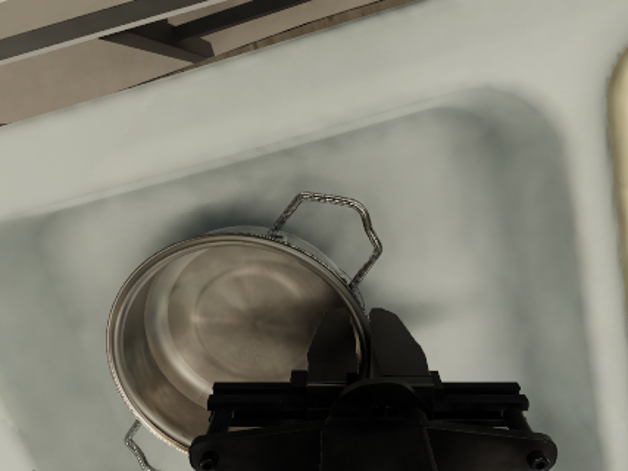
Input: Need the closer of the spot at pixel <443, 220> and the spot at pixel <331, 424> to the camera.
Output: the spot at pixel <331, 424>
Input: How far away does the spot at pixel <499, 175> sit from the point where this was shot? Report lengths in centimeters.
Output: 18.2cm
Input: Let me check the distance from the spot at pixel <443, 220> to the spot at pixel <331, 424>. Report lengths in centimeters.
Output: 10.7cm
